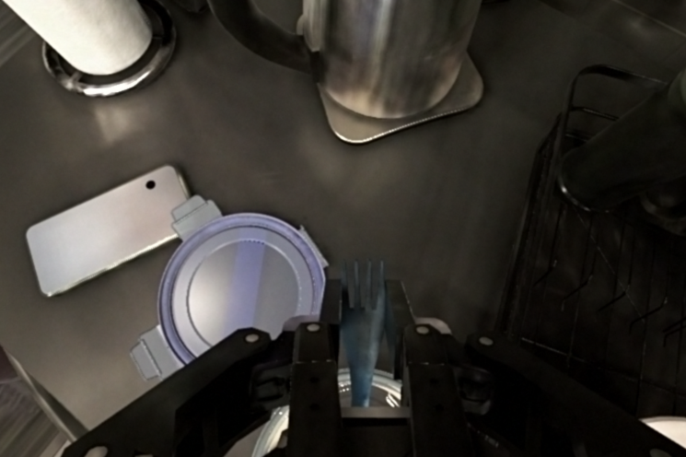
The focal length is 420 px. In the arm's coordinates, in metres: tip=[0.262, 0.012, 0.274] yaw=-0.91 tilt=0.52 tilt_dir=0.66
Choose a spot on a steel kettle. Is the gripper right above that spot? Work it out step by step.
Steel kettle: pixel (380, 7)
Spot straight below the gripper: (353, 310)
Error right in the picture ≈ 0.016 m
Error up in the picture ≈ 0.192 m
Picture right, in the arm's axes = (cos(yaw), sin(yaw)) = (cos(-0.91), sin(-0.91)) = (0.614, -0.790)
Picture up, in the arm's axes = (-sin(yaw), cos(yaw)) = (0.790, 0.614)
Move = error right · picture right + error up · picture up = 0.016 · (0.614, -0.790) + 0.192 · (0.790, 0.614) = (0.162, 0.105) m
New position = tip + move = (0.262, 0.012) + (0.162, 0.105) = (0.424, 0.117) m
Distance to move = √(0.162² + 0.105²) = 0.193 m
Lined up (within 0.02 m)? 0.193 ≥ 0.02, so no
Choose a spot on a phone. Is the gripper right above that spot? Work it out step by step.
Phone: pixel (58, 246)
Spot straight below the gripper: (353, 310)
Error right in the picture ≈ -0.268 m
Error up in the picture ≈ 0.055 m
Picture right, in the arm's axes = (cos(yaw), sin(yaw)) = (cos(-0.91), sin(-0.91)) = (0.614, -0.790)
Picture up, in the arm's axes = (-sin(yaw), cos(yaw)) = (0.790, 0.614)
Move = error right · picture right + error up · picture up = -0.268 · (0.614, -0.790) + 0.055 · (0.790, 0.614) = (-0.121, 0.245) m
New position = tip + move = (0.262, 0.012) + (-0.121, 0.245) = (0.141, 0.257) m
Distance to move = √((-0.121)² + 0.245²) = 0.273 m
Lined up (within 0.02 m)? 0.273 ≥ 0.02, so no
